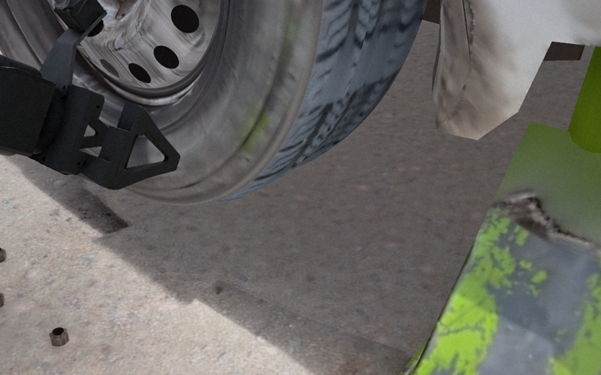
- Guess how far the spot at pixel column 597, row 156 is from the lens. [mm] Answer in a sentence.
- The spot at pixel column 597, row 156 appears at a camera distance of 541 mm.
- Please estimate how far the spot at pixel column 540, row 232 lies from the spot at pixel column 232, row 31. [mm] Answer in a sentence.
- The Euclidean distance from the spot at pixel column 540, row 232 to the spot at pixel column 232, row 31 measures 328 mm.
- How big is the depth gap between the spot at pixel column 77, row 53 and the spot at pixel column 232, row 31 in mm? Answer in a sentence.
- The depth gap between the spot at pixel column 232, row 31 and the farther spot at pixel column 77, row 53 is 257 mm.
- Which of the spot at pixel column 589, row 20 and the spot at pixel column 540, row 232 is at the front, depth-wise? Answer in a sentence.
- In the depth comparison of the spot at pixel column 589, row 20 and the spot at pixel column 540, row 232, the closer one is the spot at pixel column 589, row 20.
- Find the distance between the spot at pixel column 273, row 61 and the camera. [mm] Answer in a sentence.
- Seen from the camera, the spot at pixel column 273, row 61 lies at a depth of 519 mm.
- Need depth of the spot at pixel column 66, row 58 from the camera. [mm] Answer in a sentence.
- Relative to the camera, the spot at pixel column 66, row 58 sits at a depth of 462 mm.
